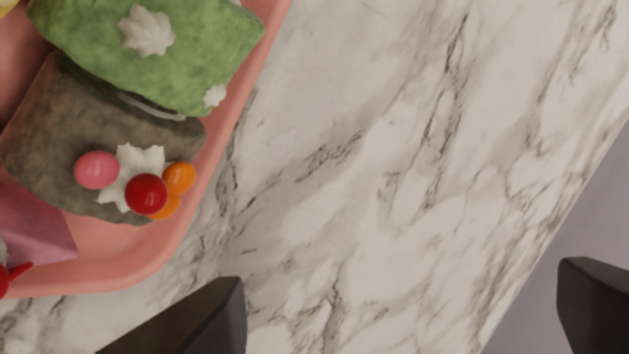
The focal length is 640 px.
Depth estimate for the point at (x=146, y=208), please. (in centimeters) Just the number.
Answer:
18.3
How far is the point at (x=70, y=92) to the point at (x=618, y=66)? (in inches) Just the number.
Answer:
14.8
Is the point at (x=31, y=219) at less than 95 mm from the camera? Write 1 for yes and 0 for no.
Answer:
0
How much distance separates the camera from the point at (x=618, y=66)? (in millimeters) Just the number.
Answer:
432
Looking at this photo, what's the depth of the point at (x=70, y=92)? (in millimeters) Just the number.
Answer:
178
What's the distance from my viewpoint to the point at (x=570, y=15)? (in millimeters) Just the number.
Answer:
363
